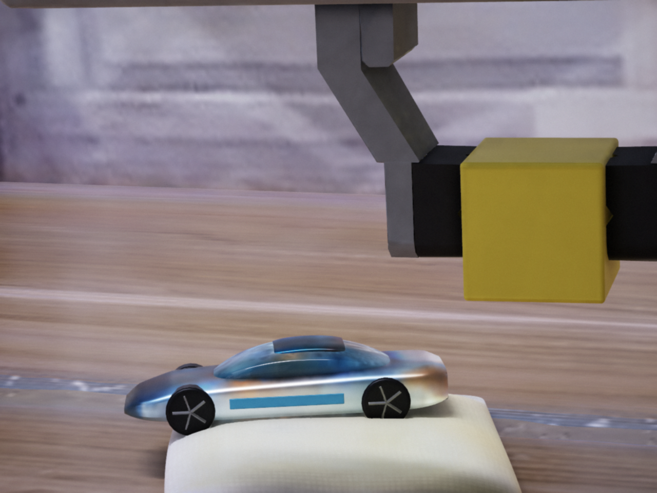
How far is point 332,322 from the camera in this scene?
2.126ft

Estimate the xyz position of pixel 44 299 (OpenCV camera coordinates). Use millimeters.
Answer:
(-91, 17, 692)

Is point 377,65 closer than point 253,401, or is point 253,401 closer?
point 377,65

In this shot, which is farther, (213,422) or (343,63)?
(213,422)

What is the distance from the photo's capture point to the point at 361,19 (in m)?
0.372

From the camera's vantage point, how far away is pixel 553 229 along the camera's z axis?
370mm

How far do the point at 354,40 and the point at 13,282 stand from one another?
0.363 meters

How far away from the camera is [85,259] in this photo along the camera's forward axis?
0.746 m

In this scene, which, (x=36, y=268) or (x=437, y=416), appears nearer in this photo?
(x=437, y=416)

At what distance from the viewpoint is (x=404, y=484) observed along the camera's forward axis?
17.93 inches

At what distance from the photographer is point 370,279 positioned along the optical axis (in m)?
0.700

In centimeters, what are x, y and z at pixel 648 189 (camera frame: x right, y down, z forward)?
(5.4, -1.0, 36.9)

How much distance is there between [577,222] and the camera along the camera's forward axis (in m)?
0.369

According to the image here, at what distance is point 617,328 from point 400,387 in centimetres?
14.1

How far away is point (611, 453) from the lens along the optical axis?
51.7cm

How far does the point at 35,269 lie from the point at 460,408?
0.251 m

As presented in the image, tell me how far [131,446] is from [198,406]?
0.043 m
